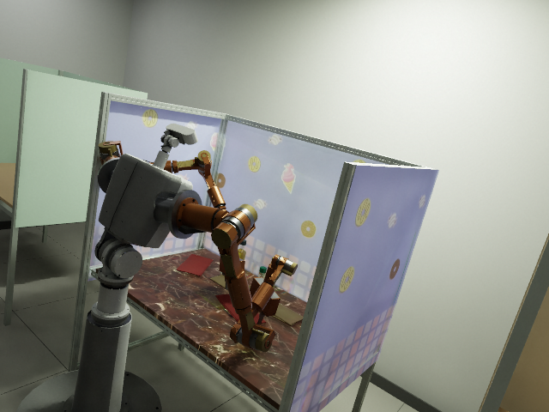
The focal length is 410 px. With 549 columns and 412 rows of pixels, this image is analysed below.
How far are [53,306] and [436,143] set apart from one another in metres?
2.756

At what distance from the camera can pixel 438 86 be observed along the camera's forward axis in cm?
247.1

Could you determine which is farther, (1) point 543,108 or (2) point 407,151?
(2) point 407,151

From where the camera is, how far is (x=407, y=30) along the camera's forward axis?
2.562 meters

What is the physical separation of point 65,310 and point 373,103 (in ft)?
8.284

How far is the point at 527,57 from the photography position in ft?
7.197

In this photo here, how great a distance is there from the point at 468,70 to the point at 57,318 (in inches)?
118.20

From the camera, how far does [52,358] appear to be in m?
2.371

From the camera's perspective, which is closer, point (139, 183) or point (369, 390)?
point (139, 183)

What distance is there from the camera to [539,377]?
1.526m

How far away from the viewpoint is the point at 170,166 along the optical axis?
187.2 cm

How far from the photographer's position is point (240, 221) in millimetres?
1260

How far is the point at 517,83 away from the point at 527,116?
187 mm

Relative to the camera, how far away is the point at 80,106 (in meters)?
2.481

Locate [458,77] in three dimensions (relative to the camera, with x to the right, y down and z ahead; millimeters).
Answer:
(1072, -747, 2403)

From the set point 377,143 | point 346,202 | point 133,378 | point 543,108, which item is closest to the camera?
point 346,202

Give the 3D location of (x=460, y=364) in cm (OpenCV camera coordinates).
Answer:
(111.9, 95.3, 248.4)
